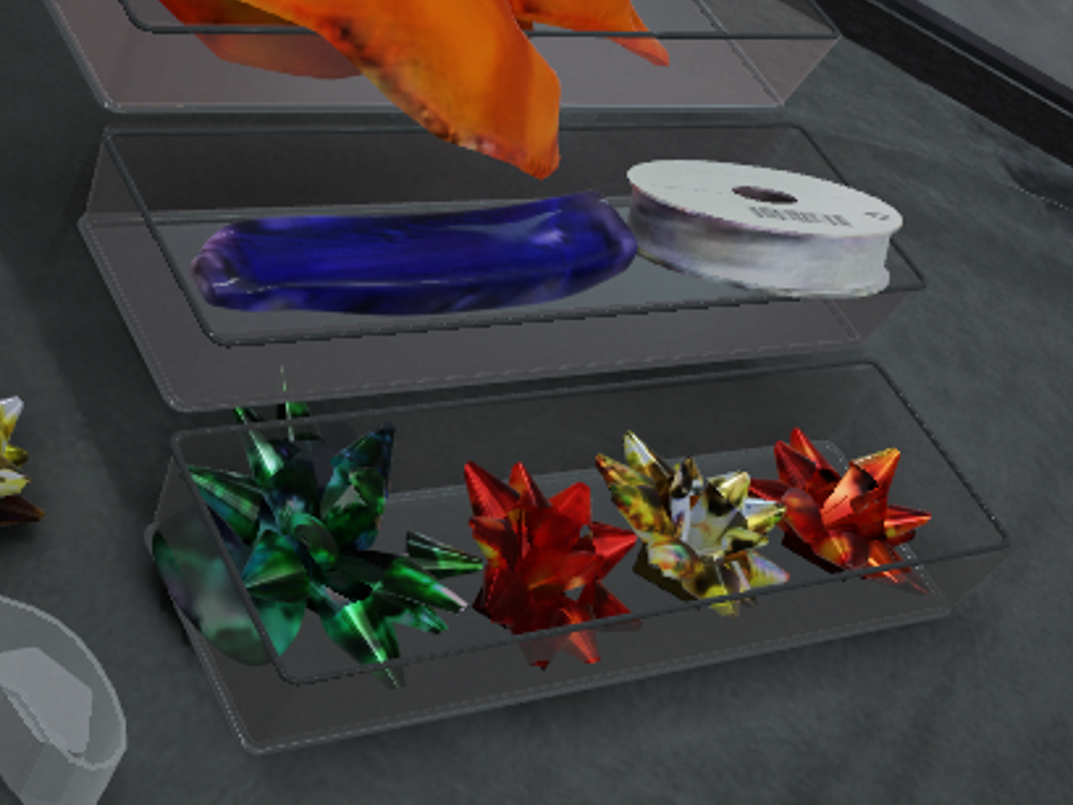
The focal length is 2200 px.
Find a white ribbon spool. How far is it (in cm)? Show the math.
Pixel: (804, 221)
Edges: (629, 203), (886, 254)
Span in the image = sqrt((886 - 629)**2 + (254 - 203)**2) = 262 px
Actual span ~ 7.7 cm
Depth = focal length * actual span / span in the image = 2200 * 7.7 / 262 = 64.7 cm
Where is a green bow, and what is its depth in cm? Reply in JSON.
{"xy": [289, 528], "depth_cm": 54.4}
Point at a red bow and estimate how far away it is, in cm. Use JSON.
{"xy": [549, 557], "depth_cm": 59.0}
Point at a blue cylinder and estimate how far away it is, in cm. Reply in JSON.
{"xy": [276, 263], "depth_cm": 58.1}
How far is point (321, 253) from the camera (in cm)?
59.2
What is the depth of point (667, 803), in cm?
56.7
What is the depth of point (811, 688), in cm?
62.3
